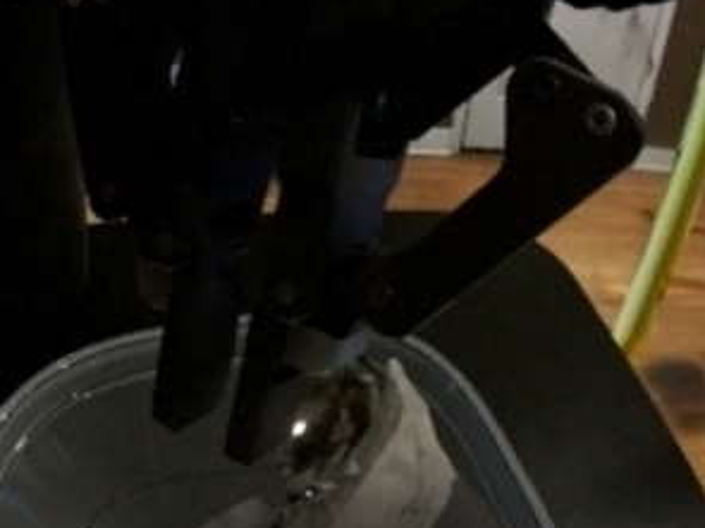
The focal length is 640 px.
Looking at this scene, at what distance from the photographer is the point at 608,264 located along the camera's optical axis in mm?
1821

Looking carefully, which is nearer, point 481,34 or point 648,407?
point 481,34

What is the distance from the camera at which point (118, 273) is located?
0.382m

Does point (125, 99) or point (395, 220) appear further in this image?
point (395, 220)

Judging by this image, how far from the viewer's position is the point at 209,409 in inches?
6.16

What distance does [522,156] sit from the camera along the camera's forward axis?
99 mm

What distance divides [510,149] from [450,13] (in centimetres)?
2.6

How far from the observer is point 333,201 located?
0.373ft

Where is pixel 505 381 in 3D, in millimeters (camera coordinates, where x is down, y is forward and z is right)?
(59, 318, 78)

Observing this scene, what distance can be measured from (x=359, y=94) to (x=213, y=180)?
0.121 feet

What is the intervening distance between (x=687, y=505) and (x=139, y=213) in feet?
0.851

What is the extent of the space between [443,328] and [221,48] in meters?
0.259

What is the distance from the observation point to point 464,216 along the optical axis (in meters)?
0.104

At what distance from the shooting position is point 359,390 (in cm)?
20.8

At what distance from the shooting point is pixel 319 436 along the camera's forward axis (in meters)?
0.206

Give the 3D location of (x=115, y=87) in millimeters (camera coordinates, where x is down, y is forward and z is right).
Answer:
(-41, 137, -53)

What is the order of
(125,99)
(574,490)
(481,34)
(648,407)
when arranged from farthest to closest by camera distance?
(648,407), (574,490), (125,99), (481,34)

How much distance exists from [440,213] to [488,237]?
1.186 ft

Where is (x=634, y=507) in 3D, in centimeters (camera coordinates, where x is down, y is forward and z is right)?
(10.6, 25.1, 12.5)

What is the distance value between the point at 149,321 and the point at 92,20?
9.30 inches

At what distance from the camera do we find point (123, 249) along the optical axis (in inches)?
15.93

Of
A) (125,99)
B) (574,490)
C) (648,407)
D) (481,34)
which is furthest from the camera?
(648,407)

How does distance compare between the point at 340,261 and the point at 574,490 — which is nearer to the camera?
the point at 340,261
